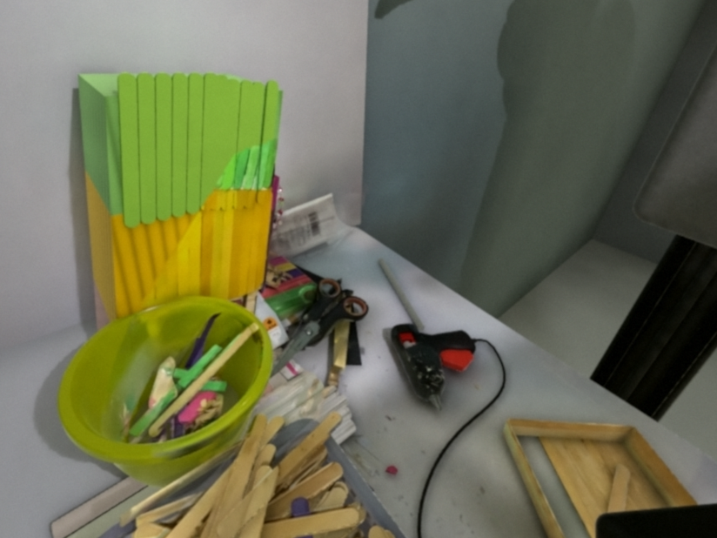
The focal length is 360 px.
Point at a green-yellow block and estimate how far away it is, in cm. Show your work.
Position in the image: (164, 229)
Opposite edges: (88, 202), (278, 188)
Span in pixels = sqrt((278 - 88)^2 + (202 - 188)^2) = 191 px
Actual span ≈ 15.3 cm
Distance from the camera = focal length * actual span / span in pixels = 360 * 15.3 / 191 = 28.8 cm
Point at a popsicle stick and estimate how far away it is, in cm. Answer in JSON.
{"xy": [254, 500], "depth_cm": 18.7}
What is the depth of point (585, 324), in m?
1.563
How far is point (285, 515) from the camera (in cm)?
19.6
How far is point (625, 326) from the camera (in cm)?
60.0
